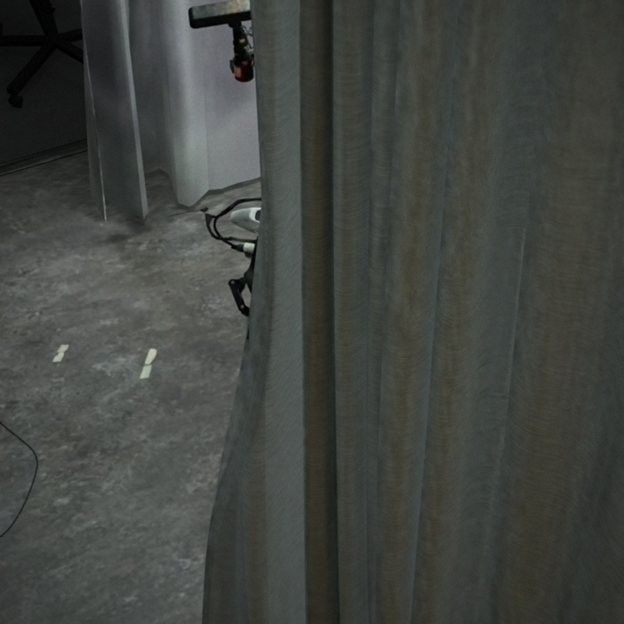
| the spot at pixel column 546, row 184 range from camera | 1.25m |
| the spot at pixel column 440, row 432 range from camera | 1.66m |
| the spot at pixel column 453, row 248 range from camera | 1.42m |
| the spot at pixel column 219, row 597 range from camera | 2.50m |
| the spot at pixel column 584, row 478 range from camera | 1.53m |
